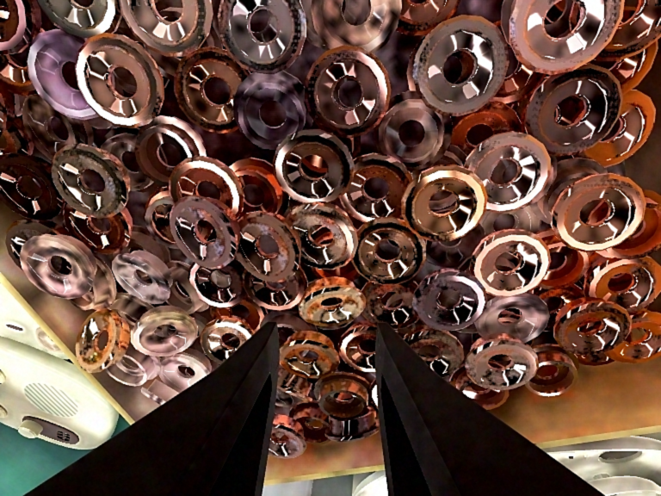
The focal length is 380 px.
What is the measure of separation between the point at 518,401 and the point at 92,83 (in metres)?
0.166

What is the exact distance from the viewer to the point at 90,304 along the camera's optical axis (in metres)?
0.128

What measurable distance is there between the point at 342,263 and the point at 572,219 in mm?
61

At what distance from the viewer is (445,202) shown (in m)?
0.113

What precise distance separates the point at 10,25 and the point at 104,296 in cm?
7.9

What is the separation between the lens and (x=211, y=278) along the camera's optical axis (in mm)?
131

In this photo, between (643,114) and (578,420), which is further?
(578,420)

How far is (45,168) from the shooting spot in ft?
0.360

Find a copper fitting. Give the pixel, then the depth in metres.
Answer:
(210, 257), 0.105 metres

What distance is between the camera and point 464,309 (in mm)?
114

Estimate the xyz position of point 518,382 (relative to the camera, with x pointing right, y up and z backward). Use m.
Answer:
(0.059, -0.042, -0.119)

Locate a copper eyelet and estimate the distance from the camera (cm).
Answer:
(323,288), 11.2 cm

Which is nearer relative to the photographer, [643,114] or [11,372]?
[643,114]

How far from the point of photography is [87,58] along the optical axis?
0.090m

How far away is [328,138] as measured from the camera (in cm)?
9.3

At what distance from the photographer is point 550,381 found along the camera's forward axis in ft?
0.442

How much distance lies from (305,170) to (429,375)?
6.5 cm

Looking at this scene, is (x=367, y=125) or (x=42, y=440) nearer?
(x=367, y=125)

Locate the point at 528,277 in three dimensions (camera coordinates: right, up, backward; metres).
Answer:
(0.056, -0.008, -0.108)
